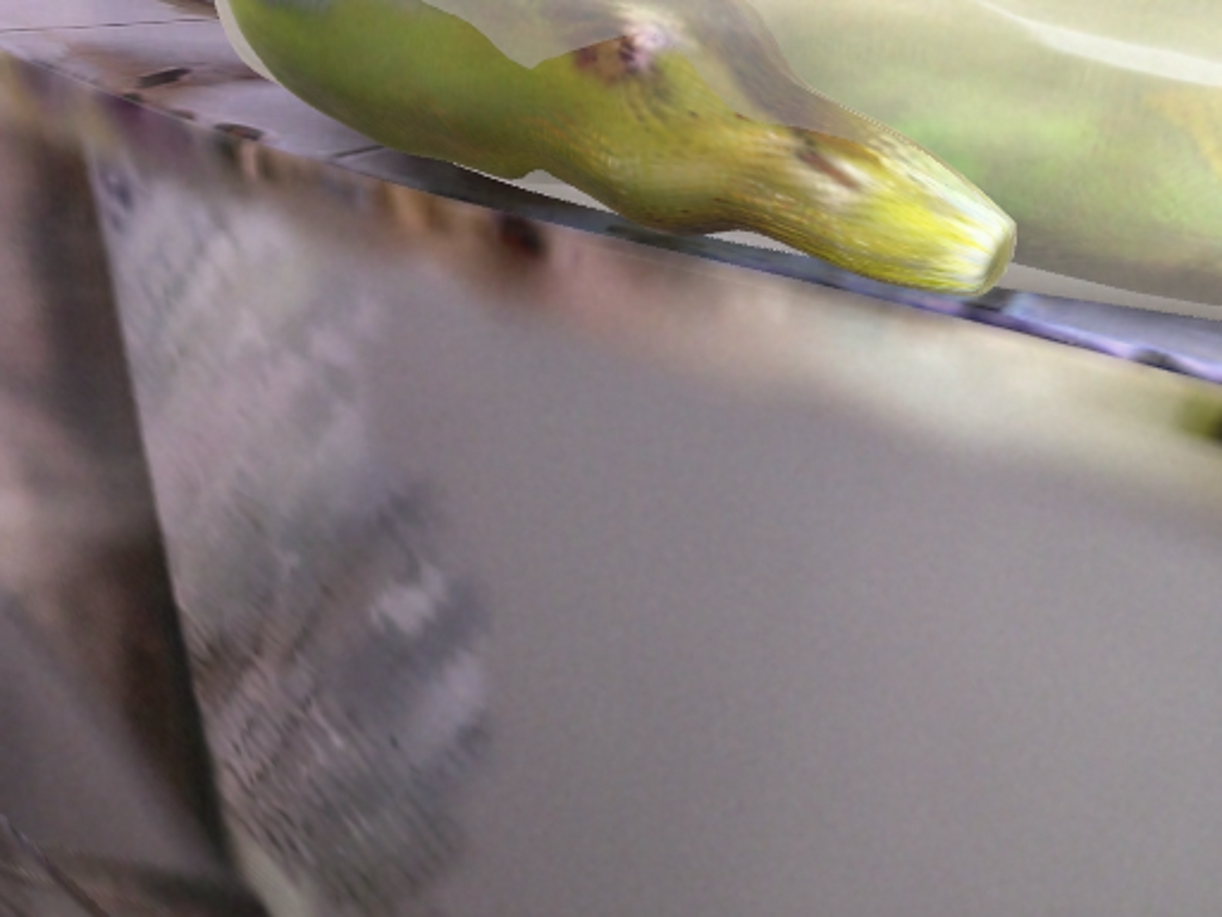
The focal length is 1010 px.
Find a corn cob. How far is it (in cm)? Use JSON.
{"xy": [645, 158], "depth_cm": 14.7}
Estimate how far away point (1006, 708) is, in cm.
17.7
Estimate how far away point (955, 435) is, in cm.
16.2
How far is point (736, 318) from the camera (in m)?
0.178
